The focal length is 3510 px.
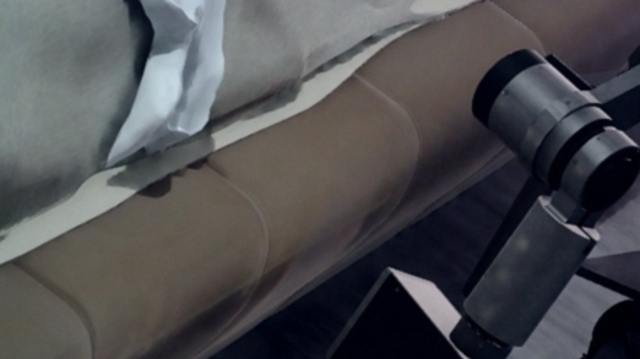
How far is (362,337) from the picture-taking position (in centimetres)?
213.0

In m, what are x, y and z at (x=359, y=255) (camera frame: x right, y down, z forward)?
(0.030, 0.057, 2.630)

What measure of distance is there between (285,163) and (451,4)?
34.7 centimetres

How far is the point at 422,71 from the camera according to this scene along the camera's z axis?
2.488 metres

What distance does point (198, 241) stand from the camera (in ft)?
7.103

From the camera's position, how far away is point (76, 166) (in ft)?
6.944

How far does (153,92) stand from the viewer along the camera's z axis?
2.128 metres

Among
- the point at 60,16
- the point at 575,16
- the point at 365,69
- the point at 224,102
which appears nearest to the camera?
the point at 60,16

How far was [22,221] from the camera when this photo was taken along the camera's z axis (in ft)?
6.803

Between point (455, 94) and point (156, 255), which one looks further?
point (455, 94)

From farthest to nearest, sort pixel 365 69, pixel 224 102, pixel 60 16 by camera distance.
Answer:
pixel 365 69
pixel 224 102
pixel 60 16

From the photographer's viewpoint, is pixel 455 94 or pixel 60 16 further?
pixel 455 94

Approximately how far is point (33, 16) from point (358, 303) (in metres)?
0.750

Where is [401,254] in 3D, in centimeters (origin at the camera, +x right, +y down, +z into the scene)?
(6.5, 6.0, 280.3)

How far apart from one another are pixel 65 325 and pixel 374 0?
0.546m

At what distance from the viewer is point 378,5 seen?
2.501m

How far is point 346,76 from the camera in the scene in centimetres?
242.2

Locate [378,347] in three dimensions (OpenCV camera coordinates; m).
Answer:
(0.035, 0.101, 2.118)

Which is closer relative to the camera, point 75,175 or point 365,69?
point 75,175

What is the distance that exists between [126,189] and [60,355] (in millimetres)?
184

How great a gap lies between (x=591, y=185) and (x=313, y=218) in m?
0.304

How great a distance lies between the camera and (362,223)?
2.390 metres

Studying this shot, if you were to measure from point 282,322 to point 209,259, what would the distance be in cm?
47.5
